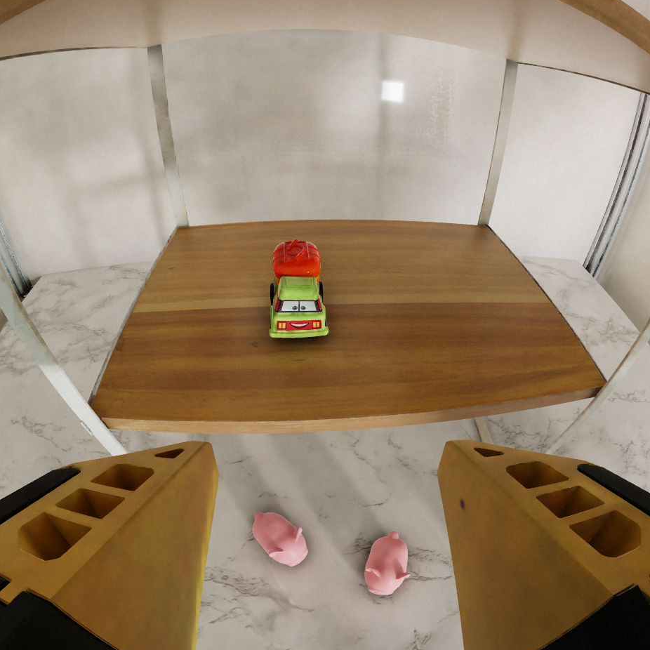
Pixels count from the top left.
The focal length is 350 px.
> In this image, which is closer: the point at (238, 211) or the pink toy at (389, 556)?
the pink toy at (389, 556)
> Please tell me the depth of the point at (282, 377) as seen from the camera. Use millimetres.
164mm
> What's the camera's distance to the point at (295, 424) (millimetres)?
149mm
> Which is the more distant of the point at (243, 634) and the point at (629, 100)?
the point at (629, 100)
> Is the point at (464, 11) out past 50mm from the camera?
yes
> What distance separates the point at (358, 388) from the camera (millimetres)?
160mm
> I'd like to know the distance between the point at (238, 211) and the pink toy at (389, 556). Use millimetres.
484mm
